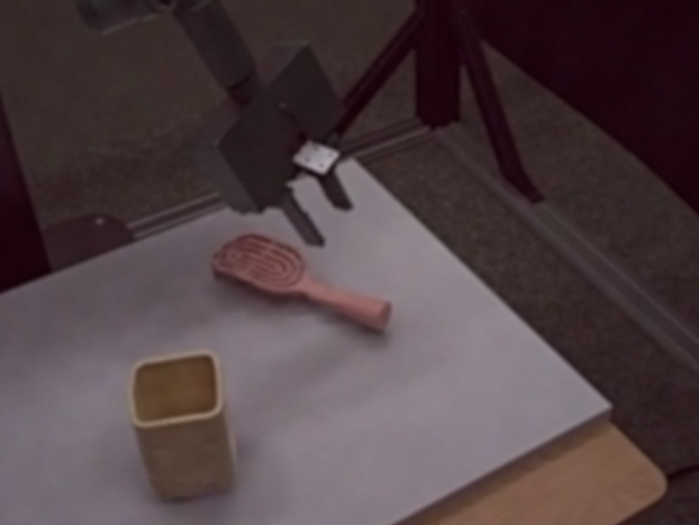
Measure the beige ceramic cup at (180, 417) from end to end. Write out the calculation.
True size ≈ 13.0 cm
Opposite edges: (169, 356), (194, 494)
Size in pixels = √((194 - 169)² + (494 - 356)²) = 140 px
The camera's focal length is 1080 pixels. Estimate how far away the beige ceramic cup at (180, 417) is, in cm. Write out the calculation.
Depth = focal length × true size / size in pixels = 1080 × 13.0 / 140 = 100.3 cm
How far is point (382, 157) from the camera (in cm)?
246.2
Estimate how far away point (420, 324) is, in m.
1.163
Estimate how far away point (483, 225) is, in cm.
226.9
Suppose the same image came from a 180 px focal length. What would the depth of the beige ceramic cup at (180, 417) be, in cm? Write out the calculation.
Depth = focal length × true size / size in pixels = 180 × 13.0 / 140 = 16.7 cm
